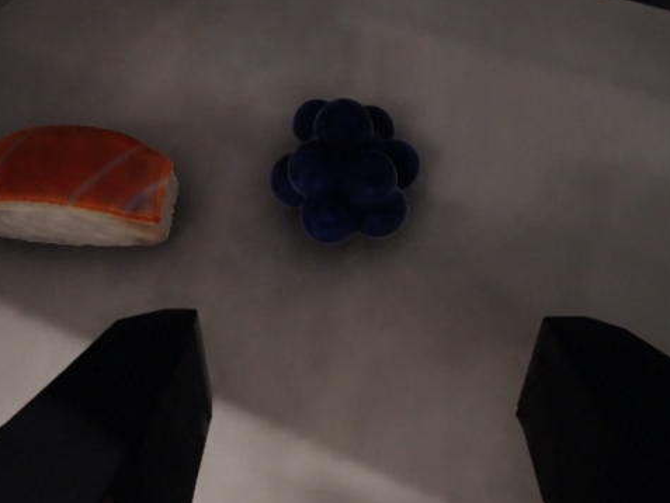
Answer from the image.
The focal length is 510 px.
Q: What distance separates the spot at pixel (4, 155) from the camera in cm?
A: 14.4 cm
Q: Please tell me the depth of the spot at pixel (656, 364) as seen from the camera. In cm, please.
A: 6.5 cm
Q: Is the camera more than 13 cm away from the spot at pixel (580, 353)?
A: Nope
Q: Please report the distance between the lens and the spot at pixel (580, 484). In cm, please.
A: 6.3 cm
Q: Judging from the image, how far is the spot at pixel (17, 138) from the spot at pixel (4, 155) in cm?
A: 0.7 cm
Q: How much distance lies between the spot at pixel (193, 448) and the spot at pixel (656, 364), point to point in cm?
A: 6.3 cm
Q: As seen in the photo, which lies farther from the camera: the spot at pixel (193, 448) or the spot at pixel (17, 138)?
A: The spot at pixel (17, 138)
